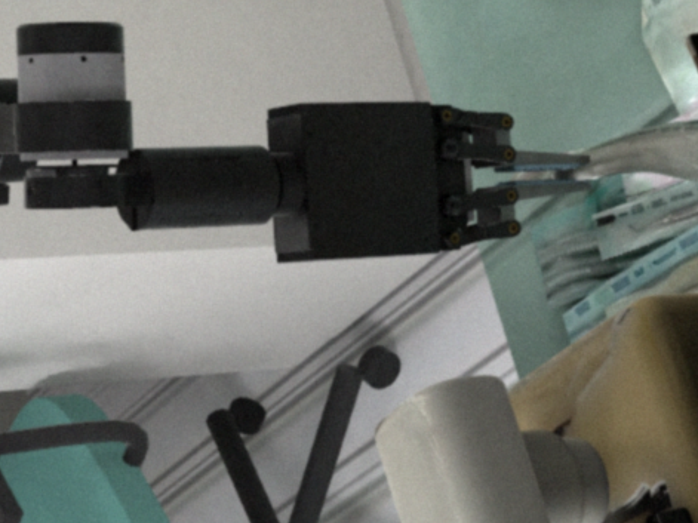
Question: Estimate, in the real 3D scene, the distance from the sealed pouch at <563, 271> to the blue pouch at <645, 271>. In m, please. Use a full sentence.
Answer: In the real scene, the sealed pouch at <563, 271> and the blue pouch at <645, 271> are separated by 0.09 metres, point to point.

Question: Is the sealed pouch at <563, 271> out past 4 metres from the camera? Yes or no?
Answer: No.

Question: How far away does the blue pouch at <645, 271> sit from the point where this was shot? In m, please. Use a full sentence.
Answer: The distance between the camera and the blue pouch at <645, 271> comes out to 1.73 metres.

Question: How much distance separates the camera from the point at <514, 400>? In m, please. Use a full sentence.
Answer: The z-distance from the camera to the point at <514, 400> is 1.29 metres.

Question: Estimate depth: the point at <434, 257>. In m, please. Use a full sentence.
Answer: Looking through the camera, the point at <434, 257> is about 3.44 metres away.

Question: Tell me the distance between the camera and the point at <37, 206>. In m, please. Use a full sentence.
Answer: The point at <37, 206> has a depth from the camera of 1.42 metres.

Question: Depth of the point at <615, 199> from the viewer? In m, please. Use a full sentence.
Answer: In this image, the depth of the point at <615, 199> is roughly 1.76 metres.

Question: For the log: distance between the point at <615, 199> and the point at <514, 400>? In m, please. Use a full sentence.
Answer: The segment joining the point at <615, 199> and the point at <514, 400> has a length of 0.49 metres.

